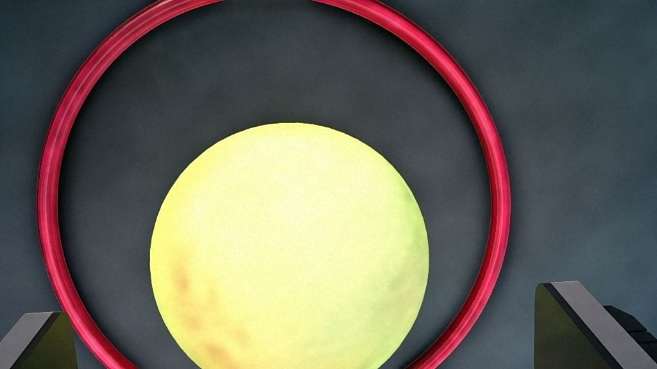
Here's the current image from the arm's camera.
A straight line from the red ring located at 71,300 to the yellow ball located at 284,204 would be 90 mm long.
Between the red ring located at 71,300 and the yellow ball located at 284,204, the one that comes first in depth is the yellow ball.
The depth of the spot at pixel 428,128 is 218 mm.
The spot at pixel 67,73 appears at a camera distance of 209 mm.
